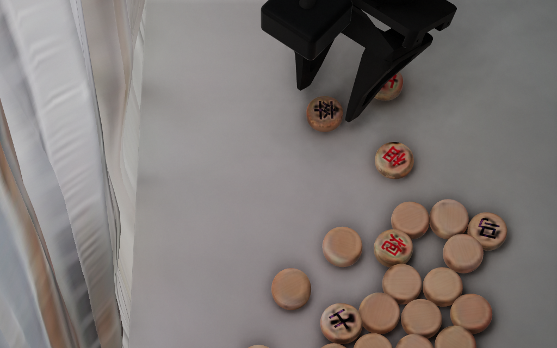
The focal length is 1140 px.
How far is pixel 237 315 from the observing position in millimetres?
761

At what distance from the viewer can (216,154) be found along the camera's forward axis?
32.32 inches

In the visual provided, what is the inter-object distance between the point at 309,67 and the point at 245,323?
18.9cm

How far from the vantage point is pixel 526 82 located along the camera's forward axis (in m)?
0.847

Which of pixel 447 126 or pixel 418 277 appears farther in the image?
pixel 447 126

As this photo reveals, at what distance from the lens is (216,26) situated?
0.875 meters

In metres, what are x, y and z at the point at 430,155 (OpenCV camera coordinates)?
(0.110, -0.014, 0.819)

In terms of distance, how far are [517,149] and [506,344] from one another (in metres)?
0.150

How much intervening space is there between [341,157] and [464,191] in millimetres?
91

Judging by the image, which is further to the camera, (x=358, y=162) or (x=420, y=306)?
(x=358, y=162)

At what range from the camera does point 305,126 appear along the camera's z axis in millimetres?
831

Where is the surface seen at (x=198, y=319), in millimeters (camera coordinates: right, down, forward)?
(-54, 98, 760)

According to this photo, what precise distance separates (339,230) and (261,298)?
0.071 m

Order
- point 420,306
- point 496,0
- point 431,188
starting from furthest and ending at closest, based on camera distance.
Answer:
point 496,0 → point 431,188 → point 420,306

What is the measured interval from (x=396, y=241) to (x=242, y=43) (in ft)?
0.667

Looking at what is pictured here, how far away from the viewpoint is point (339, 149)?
2.696ft

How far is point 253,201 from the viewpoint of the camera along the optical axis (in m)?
0.802

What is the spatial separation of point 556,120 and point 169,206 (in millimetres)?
289

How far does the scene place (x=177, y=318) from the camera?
0.761 meters

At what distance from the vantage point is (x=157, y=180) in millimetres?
811

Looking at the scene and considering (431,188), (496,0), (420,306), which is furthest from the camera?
(496,0)

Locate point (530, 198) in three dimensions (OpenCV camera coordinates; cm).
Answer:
(17.7, 1.7, 80.1)
